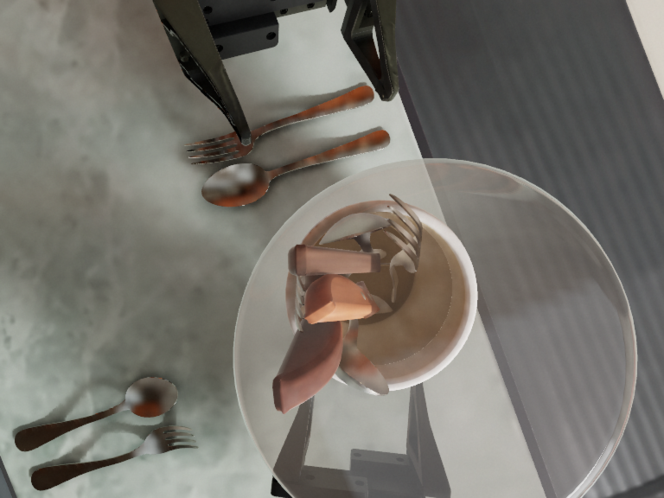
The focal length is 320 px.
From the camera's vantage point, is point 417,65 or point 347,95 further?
point 417,65

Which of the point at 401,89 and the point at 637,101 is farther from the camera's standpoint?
the point at 637,101

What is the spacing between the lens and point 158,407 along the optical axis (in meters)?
0.321

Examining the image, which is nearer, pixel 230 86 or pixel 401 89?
pixel 230 86

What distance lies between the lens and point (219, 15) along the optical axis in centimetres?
19.5

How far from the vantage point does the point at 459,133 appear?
24.64 inches

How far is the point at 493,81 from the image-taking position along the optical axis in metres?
0.623

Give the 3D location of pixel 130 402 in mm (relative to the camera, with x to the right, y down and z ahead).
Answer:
(-203, 154, 324)

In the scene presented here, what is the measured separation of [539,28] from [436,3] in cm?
20.5

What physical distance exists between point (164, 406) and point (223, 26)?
0.331 m

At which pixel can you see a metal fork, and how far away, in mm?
[361, 98], 316 mm

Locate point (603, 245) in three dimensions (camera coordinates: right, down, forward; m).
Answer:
(0.530, -0.008, 0.630)

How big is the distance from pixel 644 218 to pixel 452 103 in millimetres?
436

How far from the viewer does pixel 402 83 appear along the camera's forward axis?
32.0cm

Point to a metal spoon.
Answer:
(248, 188)

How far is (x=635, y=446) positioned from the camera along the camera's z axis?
2.103ft

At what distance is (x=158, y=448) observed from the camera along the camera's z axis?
32.8 centimetres

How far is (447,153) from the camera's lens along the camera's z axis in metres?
0.627

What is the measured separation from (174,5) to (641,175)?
825 mm
